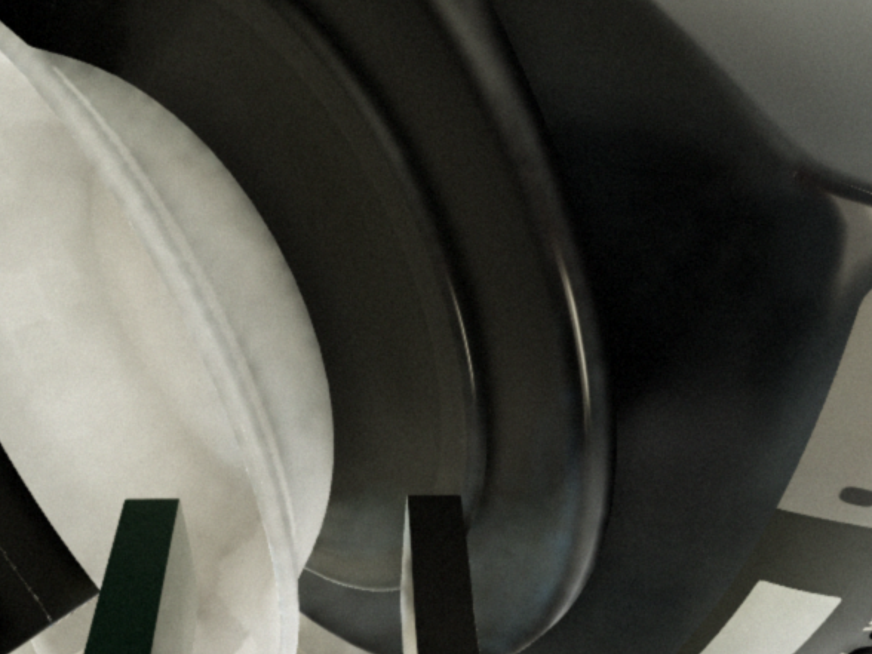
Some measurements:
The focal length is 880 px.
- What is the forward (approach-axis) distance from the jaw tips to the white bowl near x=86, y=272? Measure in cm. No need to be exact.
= 10
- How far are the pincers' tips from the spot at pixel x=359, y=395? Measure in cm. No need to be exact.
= 4
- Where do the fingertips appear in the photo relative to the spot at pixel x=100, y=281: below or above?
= Below
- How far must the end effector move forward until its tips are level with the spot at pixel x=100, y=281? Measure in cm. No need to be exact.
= 10
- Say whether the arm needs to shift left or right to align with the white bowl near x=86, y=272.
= left
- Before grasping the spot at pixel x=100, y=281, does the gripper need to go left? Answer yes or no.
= Yes
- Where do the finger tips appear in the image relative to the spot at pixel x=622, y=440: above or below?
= Below
